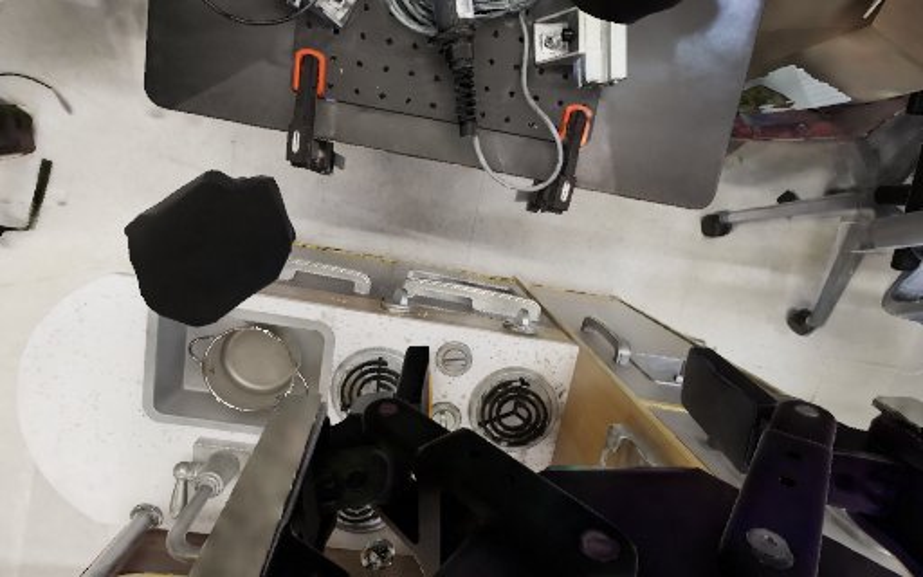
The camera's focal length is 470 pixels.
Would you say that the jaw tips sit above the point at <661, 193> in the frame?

no

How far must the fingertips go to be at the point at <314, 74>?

approximately 15.6 in

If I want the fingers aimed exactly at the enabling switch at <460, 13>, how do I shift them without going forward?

1.2 in left and 7.0 in up

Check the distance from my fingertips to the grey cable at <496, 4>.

approximately 15.2 in

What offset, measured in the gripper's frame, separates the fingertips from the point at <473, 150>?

0.7 in left, 2.4 in up and 14.1 in forward

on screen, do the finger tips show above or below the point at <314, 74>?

below

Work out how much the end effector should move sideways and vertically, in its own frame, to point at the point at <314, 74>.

6.7 in left and 5.2 in up

